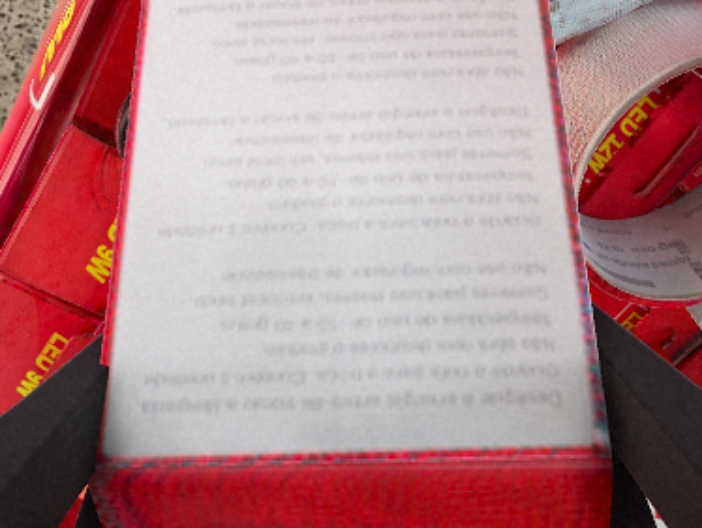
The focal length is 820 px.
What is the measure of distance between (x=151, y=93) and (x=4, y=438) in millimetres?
49

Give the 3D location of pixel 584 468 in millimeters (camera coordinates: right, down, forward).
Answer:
(25, 22, 88)

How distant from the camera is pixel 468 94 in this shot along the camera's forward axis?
106 millimetres

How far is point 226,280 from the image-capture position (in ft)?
0.322

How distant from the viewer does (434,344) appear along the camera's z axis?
0.308ft

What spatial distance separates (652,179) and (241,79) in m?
0.209

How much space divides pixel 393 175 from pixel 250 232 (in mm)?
19

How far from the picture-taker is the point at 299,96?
0.107m

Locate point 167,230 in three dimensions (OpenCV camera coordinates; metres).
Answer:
(-0.022, -0.004, 0.101)

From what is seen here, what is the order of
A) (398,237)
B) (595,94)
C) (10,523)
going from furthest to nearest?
(595,94)
(398,237)
(10,523)

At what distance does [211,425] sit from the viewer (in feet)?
0.301

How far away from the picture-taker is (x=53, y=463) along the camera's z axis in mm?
80

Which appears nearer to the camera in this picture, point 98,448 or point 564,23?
point 98,448

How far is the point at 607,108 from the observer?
0.213 meters

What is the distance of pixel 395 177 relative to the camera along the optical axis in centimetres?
10.2

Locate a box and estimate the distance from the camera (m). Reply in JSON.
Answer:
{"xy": [314, 329], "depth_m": 0.095}

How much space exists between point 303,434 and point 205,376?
13 millimetres
